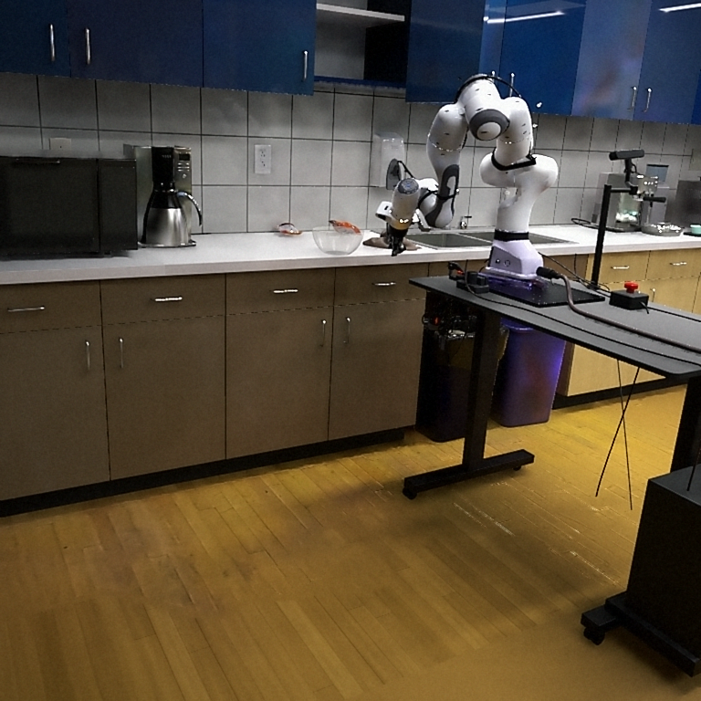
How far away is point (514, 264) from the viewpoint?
7.819 ft

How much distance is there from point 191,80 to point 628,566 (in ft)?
7.23

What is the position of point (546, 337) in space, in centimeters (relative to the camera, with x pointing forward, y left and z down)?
(330.2, -90.3, -6.1)

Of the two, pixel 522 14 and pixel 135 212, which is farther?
pixel 522 14

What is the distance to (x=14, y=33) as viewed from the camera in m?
2.19

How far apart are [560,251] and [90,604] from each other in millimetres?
2370

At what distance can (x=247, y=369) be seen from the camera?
8.701 feet

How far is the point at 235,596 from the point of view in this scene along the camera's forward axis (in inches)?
82.50

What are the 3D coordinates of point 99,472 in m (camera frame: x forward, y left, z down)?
(2.484, 0.869, 0.423)

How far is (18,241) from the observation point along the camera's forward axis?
2267 millimetres

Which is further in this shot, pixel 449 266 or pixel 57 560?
pixel 449 266

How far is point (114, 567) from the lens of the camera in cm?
220.2

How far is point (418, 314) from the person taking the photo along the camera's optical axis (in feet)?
9.74

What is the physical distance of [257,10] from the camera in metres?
2.52

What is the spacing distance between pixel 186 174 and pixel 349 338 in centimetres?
87.4

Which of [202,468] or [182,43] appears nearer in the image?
[182,43]

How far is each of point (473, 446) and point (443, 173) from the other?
3.519 feet
